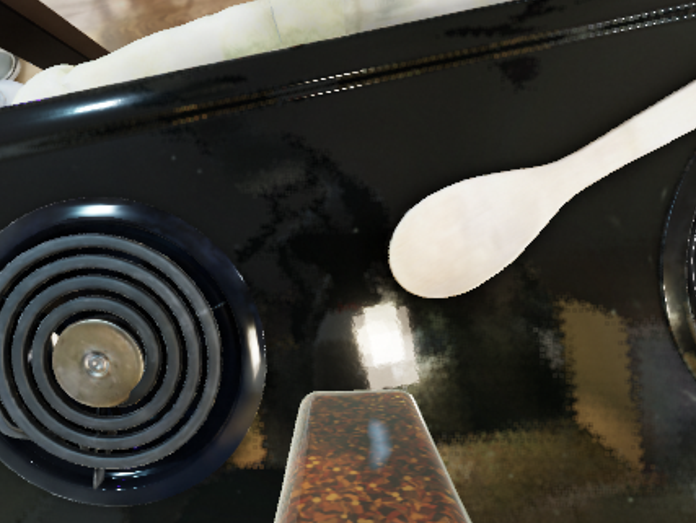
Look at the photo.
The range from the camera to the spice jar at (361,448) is 15.1 cm.
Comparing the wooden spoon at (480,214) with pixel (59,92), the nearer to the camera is the wooden spoon at (480,214).
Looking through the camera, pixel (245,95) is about 23.7 cm away.
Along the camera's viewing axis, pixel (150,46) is 29.5 cm out.
